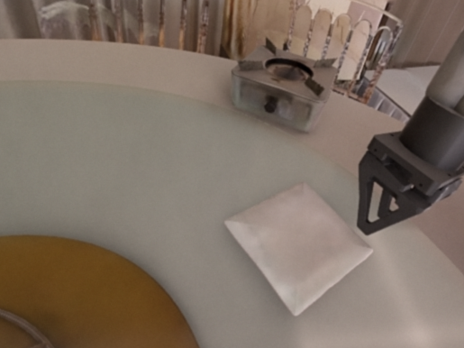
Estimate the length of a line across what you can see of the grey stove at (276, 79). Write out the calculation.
Actual size ≈ 17.3 cm
Edges: (235, 66), (328, 97)
Apparent size = √((328 - 235)² + (97 - 66)²) = 98 px
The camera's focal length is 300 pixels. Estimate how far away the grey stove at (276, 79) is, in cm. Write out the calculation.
Depth = focal length · actual size / apparent size = 300 · 17.3 / 98 = 53.0 cm
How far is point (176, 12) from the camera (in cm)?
173.1
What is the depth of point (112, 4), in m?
1.71
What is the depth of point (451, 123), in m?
0.23
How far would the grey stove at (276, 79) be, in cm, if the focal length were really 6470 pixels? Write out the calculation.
Depth = focal length · actual size / apparent size = 6470 · 17.3 / 98 = 1142.2 cm
